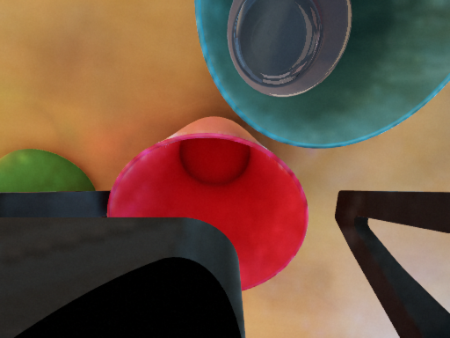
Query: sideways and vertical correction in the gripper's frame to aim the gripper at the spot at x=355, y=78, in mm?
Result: right 53 / up 55
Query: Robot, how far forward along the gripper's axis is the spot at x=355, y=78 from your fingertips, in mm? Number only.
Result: 7
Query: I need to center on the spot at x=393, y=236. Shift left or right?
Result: right
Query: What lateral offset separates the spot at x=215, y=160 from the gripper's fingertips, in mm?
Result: left 9
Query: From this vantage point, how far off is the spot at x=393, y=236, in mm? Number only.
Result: 197
